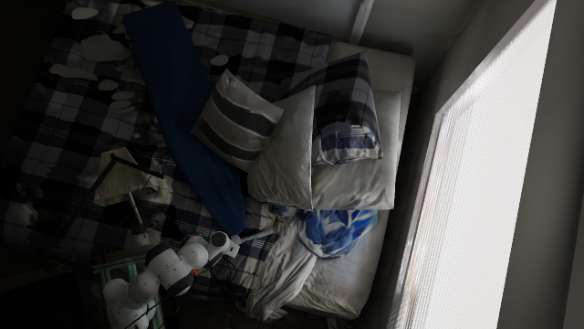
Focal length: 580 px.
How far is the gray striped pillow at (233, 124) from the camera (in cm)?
298.9
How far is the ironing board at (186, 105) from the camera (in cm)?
316.3
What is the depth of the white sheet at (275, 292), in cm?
299.0
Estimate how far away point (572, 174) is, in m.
1.36
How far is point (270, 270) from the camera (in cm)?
293.2
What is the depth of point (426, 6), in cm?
298.4
